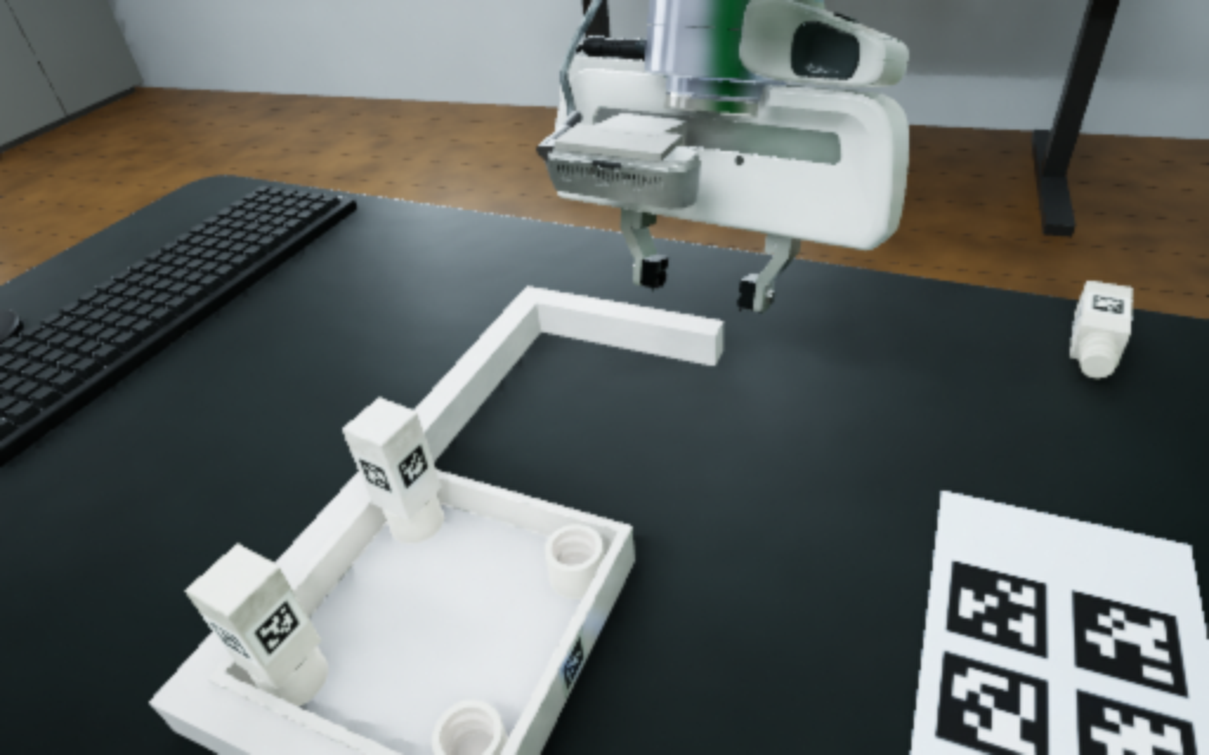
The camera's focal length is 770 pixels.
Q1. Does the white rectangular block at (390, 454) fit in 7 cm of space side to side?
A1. Yes.

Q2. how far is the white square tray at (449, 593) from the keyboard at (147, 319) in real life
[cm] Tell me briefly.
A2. It comes to 43.4 cm.

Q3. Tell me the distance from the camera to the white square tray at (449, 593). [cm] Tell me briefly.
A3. Roughly 44.1 cm from the viewpoint.

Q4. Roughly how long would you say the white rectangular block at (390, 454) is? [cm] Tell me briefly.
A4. It measures roughly 6.9 cm.

